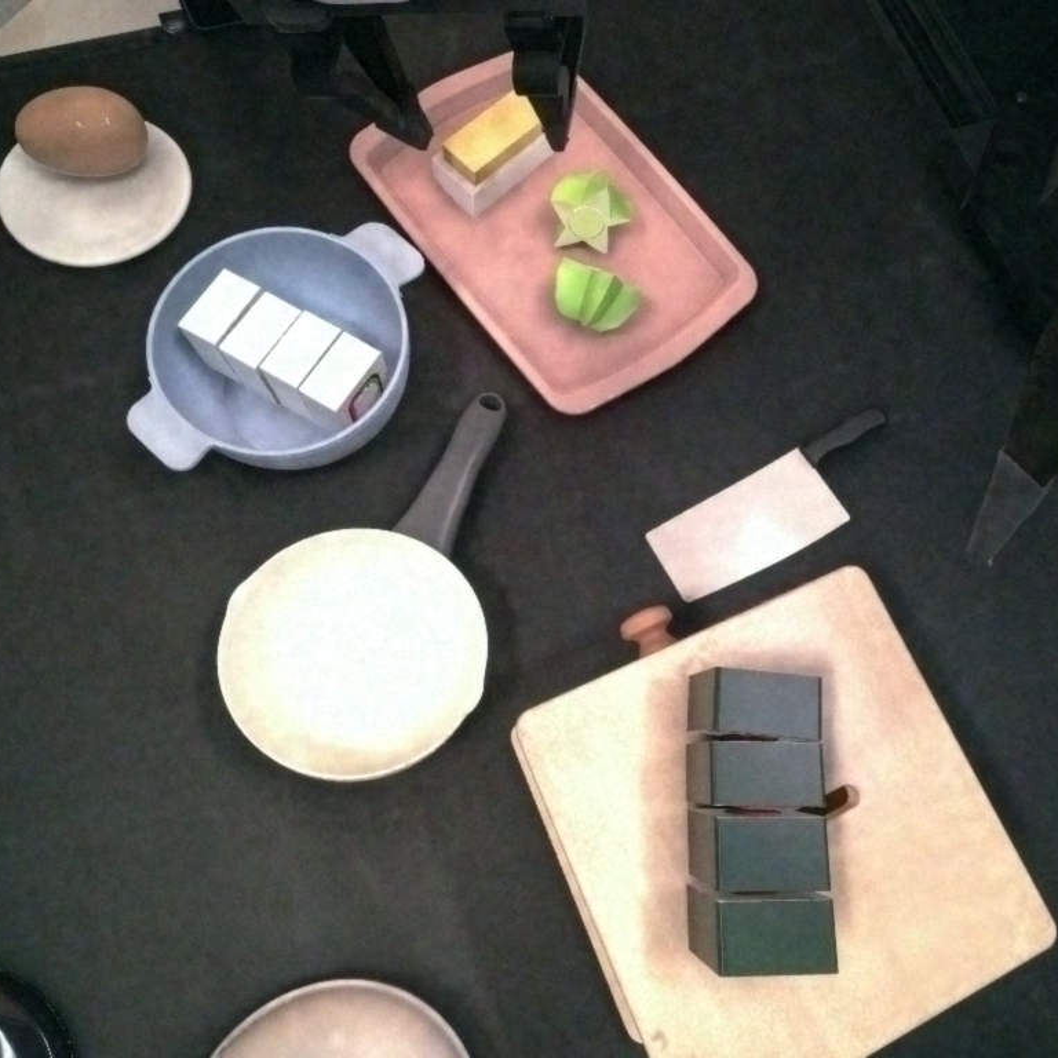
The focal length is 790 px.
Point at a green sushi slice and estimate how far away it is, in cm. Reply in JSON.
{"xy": [723, 846], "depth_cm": 23.7}
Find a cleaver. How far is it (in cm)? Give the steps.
Location: (776, 498)
Endpoints: (761, 468), (806, 546)
Apparent span = √((806 − 761)² + (546 − 468)²) = 90 px
True span ≈ 4.8 cm
Depth = focal length × true span ÷ apparent span = 790 × 4.8 ÷ 90 = 42.1 cm
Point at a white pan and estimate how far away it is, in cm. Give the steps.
Location: (389, 616)
Endpoints: (344, 529), (479, 702)
Apparent span = √((479 − 344)² + (702 − 529)²) = 219 px
True span ≈ 10.4 cm
Depth = focal length × true span ÷ apparent span = 790 × 10.4 ÷ 219 = 37.5 cm
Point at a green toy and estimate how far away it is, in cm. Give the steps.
Location: (582, 288)
Endpoints: (556, 284), (632, 312)
Apparent span = √((632 − 556)² + (312 − 284)²) = 81 px
True span ≈ 4.3 cm
Depth = focal length × true span ÷ apparent span = 790 × 4.3 ÷ 81 = 41.9 cm
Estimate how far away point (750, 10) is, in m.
0.53
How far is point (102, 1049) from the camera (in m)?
0.33
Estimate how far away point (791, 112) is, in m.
0.51
